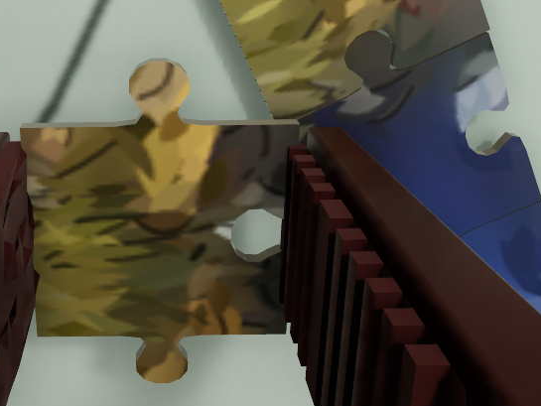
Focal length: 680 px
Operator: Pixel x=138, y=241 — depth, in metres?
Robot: Depth: 0.08m.
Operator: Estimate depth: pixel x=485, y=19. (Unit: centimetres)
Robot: Roughly 10cm from the viewpoint.
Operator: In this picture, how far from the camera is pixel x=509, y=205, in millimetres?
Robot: It's 109mm away.
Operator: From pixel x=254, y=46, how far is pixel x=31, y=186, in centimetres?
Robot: Roughly 4cm in a straight line.
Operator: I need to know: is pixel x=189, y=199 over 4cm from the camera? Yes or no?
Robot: yes
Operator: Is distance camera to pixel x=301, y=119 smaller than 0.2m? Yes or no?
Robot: yes
